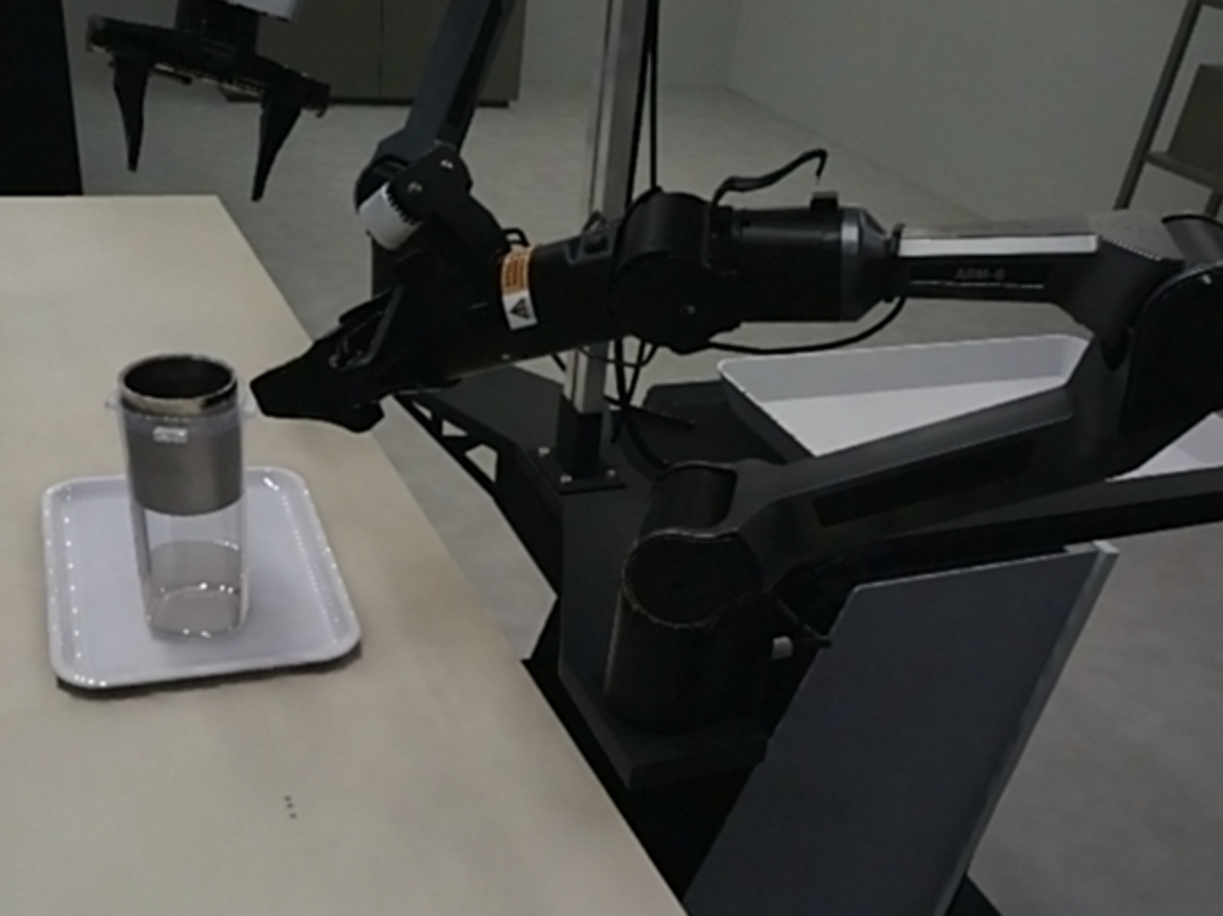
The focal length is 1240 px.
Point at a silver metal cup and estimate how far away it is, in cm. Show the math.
Location: (160, 378)
Endpoints: (117, 386), (236, 386)
Apparent size = 236 − 117 = 119 px
Real size ≈ 6.8 cm
Distance = focal length × real size / apparent size = 1240 × 6.8 / 119 = 70.9 cm
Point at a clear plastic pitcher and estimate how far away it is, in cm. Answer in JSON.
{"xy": [164, 485], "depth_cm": 75.9}
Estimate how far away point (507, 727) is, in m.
0.805
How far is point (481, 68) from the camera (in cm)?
107.7
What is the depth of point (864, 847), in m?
1.157
